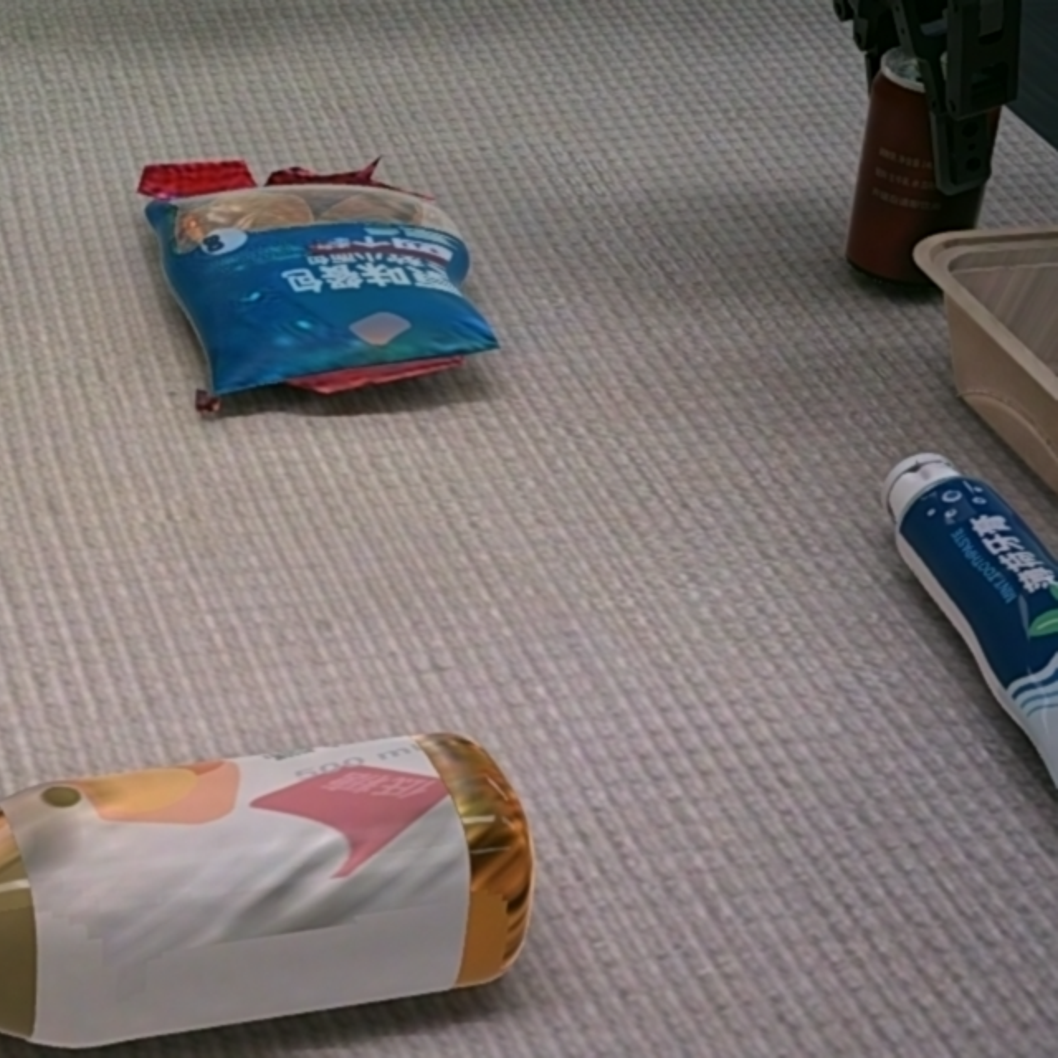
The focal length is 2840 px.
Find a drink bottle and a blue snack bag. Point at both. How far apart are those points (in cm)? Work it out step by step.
Drink bottle: pixel (85, 964), depth ≈ 72.6 cm
Blue snack bag: pixel (382, 293), depth ≈ 108.4 cm
Offset across the image ≈ 22.4 cm
Depth offset = 108.4 - 72.6 = 35.8 cm
Distance = √(offset across the image² + depth offset²) = √(22.4² + 35.8²) = 42.2 cm
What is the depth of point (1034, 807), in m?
0.874
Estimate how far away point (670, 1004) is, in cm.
78.6
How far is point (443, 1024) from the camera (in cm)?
77.5
